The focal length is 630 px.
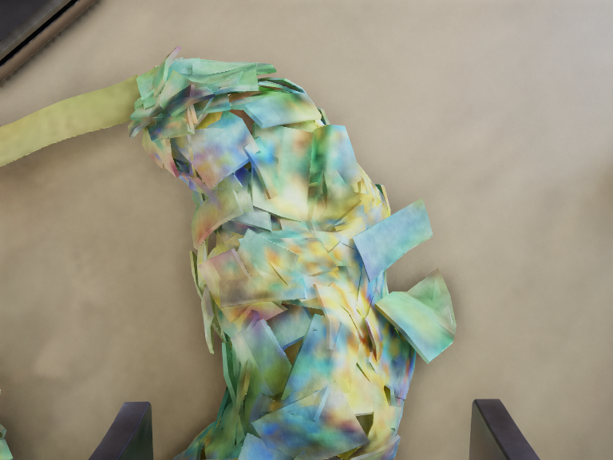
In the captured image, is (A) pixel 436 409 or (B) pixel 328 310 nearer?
(B) pixel 328 310

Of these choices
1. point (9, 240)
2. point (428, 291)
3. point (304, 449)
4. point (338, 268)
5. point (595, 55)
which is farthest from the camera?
point (595, 55)

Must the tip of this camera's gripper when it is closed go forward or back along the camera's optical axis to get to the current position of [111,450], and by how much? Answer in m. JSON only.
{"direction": "back", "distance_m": 0.041}

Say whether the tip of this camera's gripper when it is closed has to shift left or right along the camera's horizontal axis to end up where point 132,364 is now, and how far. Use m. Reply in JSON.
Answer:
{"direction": "left", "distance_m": 0.067}

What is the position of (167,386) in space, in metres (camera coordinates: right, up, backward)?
(-0.052, -0.058, -0.232)

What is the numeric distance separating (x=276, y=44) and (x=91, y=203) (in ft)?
0.334

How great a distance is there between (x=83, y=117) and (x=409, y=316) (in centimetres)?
13.6

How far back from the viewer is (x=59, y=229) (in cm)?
24.8

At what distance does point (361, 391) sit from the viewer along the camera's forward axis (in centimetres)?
18.0

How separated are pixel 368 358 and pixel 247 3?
16.7cm

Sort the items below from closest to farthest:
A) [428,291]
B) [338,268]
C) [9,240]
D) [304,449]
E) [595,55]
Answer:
[304,449] → [338,268] → [428,291] → [9,240] → [595,55]

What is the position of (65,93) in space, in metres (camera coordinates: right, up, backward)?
(-0.101, 0.057, -0.263)

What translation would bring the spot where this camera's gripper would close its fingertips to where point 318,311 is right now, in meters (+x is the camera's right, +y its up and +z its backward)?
(0.002, 0.029, -0.007)

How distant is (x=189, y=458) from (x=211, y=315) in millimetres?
48

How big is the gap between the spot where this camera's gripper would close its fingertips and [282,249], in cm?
4.9

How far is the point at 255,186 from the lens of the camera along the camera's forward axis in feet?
0.641

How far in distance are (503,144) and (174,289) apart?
145mm

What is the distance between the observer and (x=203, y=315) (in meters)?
0.196

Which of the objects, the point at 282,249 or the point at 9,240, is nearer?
the point at 282,249

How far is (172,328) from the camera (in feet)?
0.780

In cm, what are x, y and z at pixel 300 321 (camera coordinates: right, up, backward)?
(-0.2, -2.7, -18.5)

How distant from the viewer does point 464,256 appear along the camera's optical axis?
24.5cm

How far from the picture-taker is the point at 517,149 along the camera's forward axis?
0.843ft

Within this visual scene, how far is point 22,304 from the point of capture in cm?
24.0

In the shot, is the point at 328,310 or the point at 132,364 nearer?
the point at 328,310

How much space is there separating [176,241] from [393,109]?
0.340 feet

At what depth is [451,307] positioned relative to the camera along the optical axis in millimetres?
228
